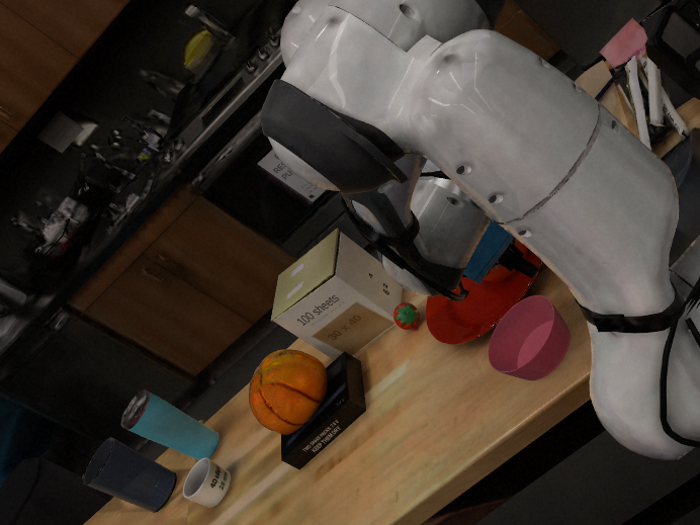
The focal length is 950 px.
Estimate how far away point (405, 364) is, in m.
1.53
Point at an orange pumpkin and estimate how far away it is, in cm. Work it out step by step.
Pixel: (279, 385)
Edge pixels: (267, 428), (305, 353)
Apparent size = √((305 - 267)² + (428 - 353)²) = 84 px
Real size ≈ 13.7 cm
Distance from the camera = focal length · real size / apparent size = 950 · 13.7 / 84 = 154.9 cm
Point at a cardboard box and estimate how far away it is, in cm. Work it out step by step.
Pixel: (340, 325)
Edge pixels: (298, 260), (370, 342)
Apparent size = √((370 - 298)² + (342 - 260)²) = 109 px
Real size ≈ 19.3 cm
Distance from the camera = focal length · real size / apparent size = 950 · 19.3 / 109 = 168.2 cm
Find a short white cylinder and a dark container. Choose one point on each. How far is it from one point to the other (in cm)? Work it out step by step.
Short white cylinder: pixel (203, 479), depth ≈ 179.2 cm
Dark container: pixel (151, 482), depth ≈ 188.8 cm
Gap in the image plane ≈ 13.4 cm
Depth gap = 188.8 - 179.2 = 9.6 cm
Straight-line distance = √(gap in the image plane² + depth gap²) = √(13.4² + 9.6²) = 16.5 cm
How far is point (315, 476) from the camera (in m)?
1.55
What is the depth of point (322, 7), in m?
0.75
